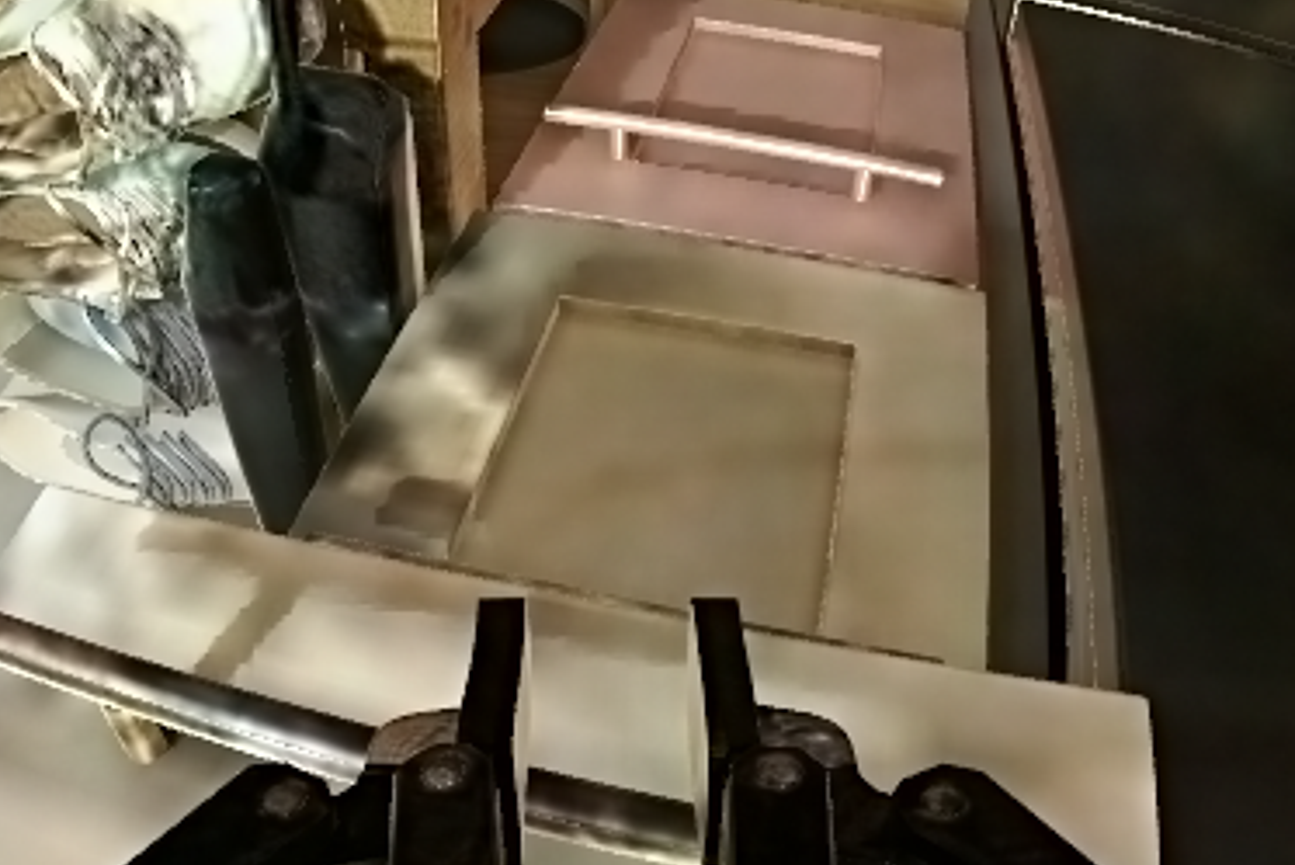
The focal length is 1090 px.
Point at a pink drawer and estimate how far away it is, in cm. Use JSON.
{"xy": [862, 158], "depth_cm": 51.0}
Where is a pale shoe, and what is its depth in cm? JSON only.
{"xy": [78, 85], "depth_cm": 40.3}
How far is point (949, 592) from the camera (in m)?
0.368
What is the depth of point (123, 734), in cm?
18.1
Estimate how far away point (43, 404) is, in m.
0.585
